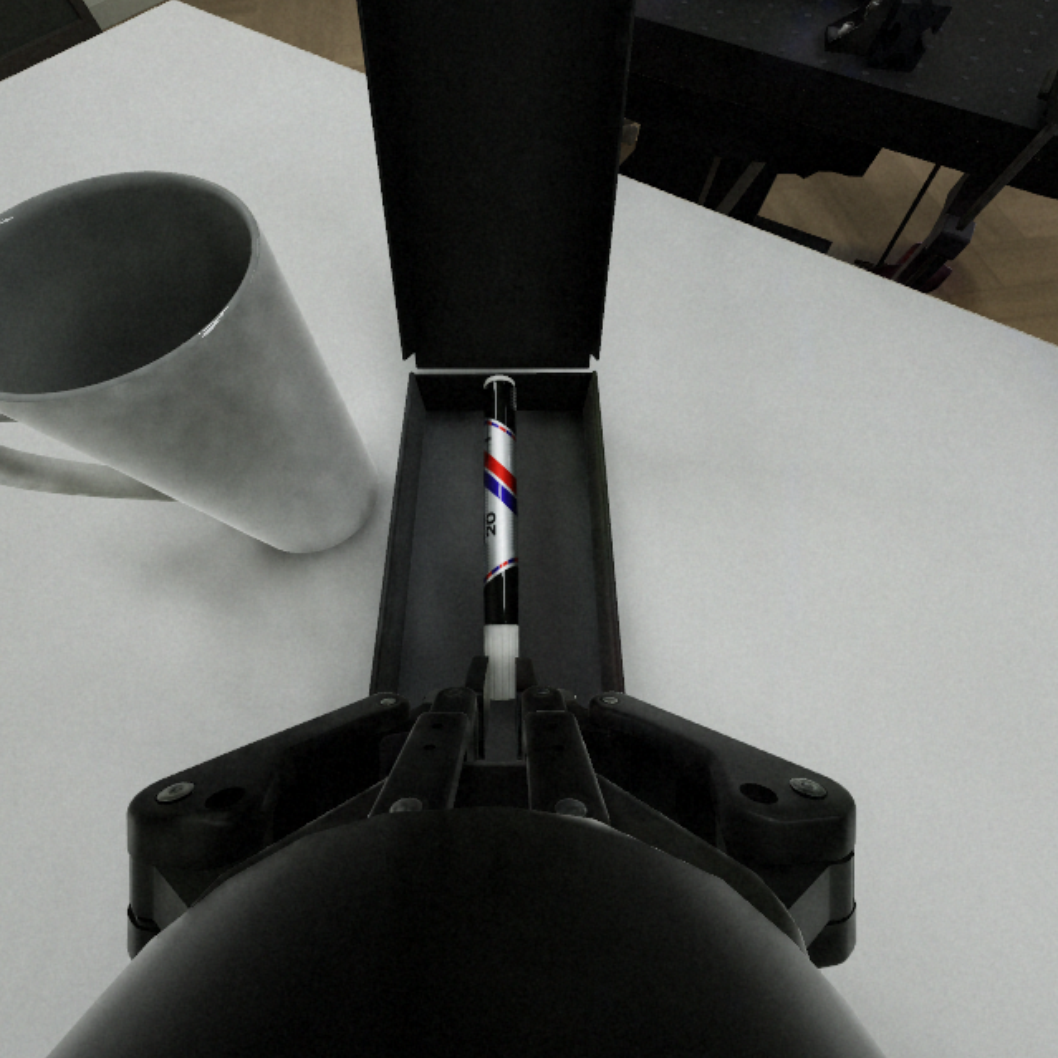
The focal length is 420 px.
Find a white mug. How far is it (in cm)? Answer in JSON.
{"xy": [115, 285], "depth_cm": 14.0}
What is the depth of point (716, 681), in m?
0.189
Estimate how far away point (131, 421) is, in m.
0.103
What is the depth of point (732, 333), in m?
0.265
